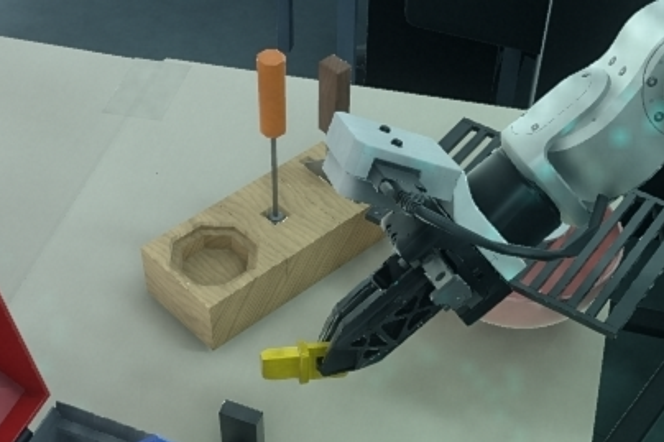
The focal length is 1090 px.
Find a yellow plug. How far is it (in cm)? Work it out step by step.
Location: (278, 360)
Edge pixels: (298, 340), (306, 384)
Span in pixels = √((306 - 298)² + (384 - 340)²) = 45 px
True span ≈ 2.3 cm
Depth = focal length · true span / span in pixels = 1090 · 2.3 / 45 = 55.7 cm
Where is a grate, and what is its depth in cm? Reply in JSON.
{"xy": [627, 232], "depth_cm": 69.2}
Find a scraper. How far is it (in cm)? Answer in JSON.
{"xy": [331, 73], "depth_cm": 68.0}
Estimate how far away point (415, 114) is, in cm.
87.3
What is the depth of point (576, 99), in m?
0.502
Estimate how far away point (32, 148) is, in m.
0.849
